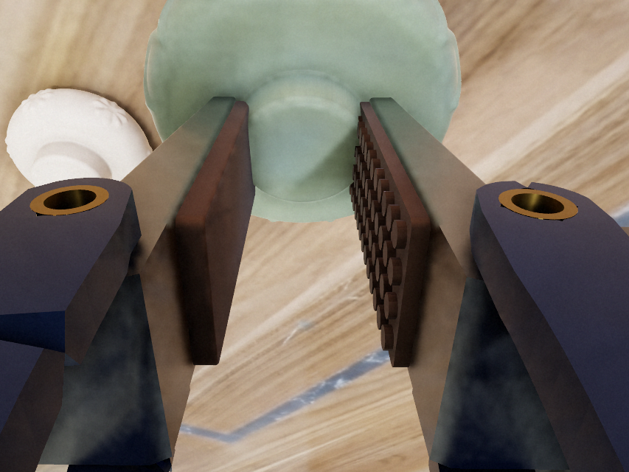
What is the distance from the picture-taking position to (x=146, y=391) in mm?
44

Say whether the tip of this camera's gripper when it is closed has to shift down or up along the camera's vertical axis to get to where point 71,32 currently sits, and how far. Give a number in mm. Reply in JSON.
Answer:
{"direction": "up", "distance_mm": 50}

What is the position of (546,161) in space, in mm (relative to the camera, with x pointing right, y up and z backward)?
(97, 31, -205)

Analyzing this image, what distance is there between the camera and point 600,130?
0.636ft

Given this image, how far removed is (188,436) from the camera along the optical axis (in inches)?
17.88

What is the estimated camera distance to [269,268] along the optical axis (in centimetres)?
25.8

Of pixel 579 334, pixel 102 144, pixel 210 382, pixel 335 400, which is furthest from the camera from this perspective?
pixel 335 400

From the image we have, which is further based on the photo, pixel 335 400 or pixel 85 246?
pixel 335 400

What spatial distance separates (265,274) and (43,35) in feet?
0.492

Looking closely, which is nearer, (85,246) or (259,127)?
(85,246)

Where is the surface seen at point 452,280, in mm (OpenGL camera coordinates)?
(12, -4, -42)

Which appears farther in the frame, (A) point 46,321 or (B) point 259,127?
(B) point 259,127

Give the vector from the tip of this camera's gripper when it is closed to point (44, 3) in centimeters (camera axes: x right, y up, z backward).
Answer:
(-8.3, 5.7, -5.2)

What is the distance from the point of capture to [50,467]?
0.527 m

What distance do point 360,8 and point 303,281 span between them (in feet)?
0.644

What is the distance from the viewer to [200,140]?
0.069m

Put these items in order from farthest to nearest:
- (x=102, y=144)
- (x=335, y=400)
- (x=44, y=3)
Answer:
(x=335, y=400)
(x=102, y=144)
(x=44, y=3)

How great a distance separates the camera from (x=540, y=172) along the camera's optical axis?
8.28 inches

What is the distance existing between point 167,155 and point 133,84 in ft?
0.418

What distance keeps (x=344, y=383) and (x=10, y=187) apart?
0.854 feet

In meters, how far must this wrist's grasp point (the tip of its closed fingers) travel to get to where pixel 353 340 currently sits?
0.238

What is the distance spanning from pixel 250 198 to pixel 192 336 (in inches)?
1.67

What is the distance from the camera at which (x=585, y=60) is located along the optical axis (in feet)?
0.562

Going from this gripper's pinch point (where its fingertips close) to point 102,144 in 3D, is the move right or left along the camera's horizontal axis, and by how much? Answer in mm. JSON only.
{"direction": "left", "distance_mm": 74}

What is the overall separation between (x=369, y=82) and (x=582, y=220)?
62 mm

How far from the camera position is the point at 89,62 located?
16.6cm

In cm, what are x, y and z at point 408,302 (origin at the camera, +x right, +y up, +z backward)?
(1.0, -0.7, -5.4)
